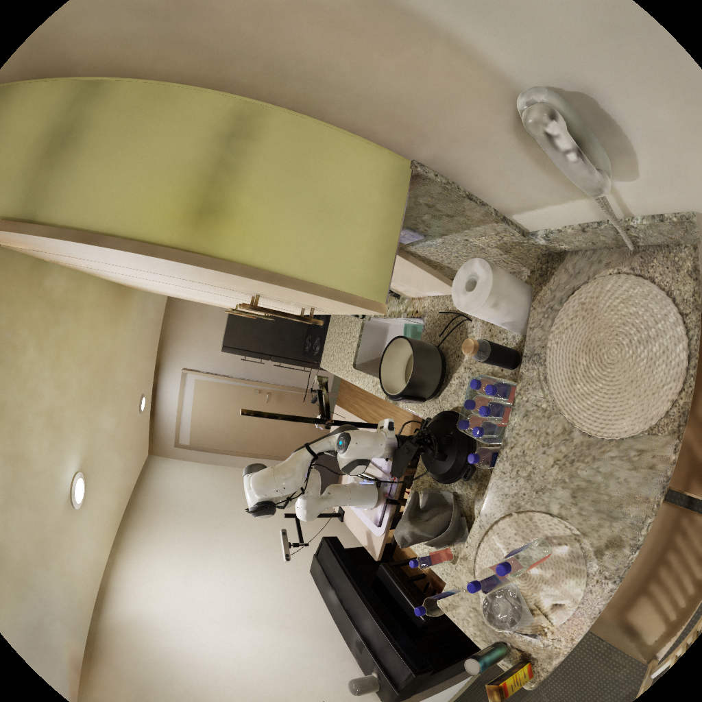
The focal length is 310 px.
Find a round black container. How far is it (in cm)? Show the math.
Position in the image: (430, 378)
Opposite edges: (404, 402), (420, 340)
Span in the image = √((420 − 404)² + (402 − 340)²) = 64 px
Real span ≈ 25.6 cm
Depth = focal length × real span ÷ span in the image = 310 × 25.6 ÷ 64 = 124.0 cm
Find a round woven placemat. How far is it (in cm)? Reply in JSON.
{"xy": [617, 362], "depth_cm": 50.9}
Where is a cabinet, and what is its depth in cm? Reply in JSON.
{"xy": [216, 271], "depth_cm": 43.7}
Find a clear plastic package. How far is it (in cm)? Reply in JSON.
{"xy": [509, 609], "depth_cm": 53.3}
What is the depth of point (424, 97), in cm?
35.3
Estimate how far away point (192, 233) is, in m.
0.410
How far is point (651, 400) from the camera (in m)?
0.418
